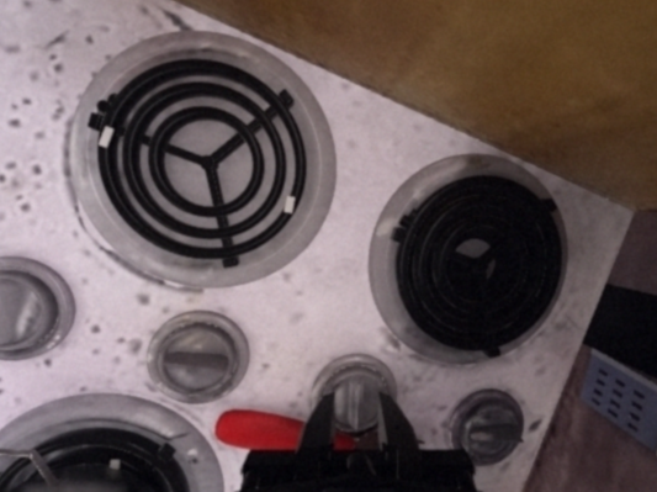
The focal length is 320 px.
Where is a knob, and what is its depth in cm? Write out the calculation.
Position in the image: (38, 307)
Opposite edges: (17, 256), (17, 360)
Size in the image = 360 − 256 = 104 px
Actual size ≈ 5.4 cm
Depth = focal length × actual size ÷ size in the image = 320 × 5.4 ÷ 104 = 16.6 cm
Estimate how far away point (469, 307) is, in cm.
19.1
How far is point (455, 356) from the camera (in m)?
0.203
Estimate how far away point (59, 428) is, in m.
0.171
